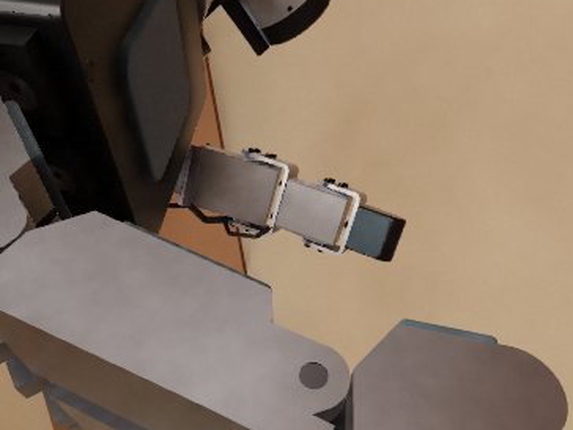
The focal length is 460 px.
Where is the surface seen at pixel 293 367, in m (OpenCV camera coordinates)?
(0.001, 0.021, 0.060)

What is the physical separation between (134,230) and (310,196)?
17.5 cm

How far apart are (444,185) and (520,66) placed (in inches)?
11.97

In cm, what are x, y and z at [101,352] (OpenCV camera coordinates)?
(-2.5, 1.9, 6.1)

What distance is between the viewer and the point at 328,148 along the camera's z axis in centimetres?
121.8

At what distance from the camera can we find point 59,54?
12.8 centimetres

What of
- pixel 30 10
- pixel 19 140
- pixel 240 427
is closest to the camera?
pixel 240 427

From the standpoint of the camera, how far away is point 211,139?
127.1 cm

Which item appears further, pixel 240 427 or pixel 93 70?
pixel 93 70

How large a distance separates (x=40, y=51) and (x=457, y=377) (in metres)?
0.124

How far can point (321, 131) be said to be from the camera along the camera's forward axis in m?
1.219

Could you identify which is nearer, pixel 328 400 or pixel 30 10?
pixel 328 400

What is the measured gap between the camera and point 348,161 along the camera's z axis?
47.54 inches

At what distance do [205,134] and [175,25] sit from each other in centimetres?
109.9

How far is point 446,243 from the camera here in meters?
1.161

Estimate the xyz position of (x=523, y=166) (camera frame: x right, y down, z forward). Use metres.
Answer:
(0.568, -0.111, 1.102)

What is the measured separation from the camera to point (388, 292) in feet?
3.968

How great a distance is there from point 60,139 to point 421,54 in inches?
44.43

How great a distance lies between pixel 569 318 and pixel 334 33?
917mm

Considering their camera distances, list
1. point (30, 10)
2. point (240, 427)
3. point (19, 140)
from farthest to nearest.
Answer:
point (30, 10) > point (19, 140) > point (240, 427)

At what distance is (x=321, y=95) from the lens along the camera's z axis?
1.211 metres

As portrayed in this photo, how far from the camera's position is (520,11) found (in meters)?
1.082
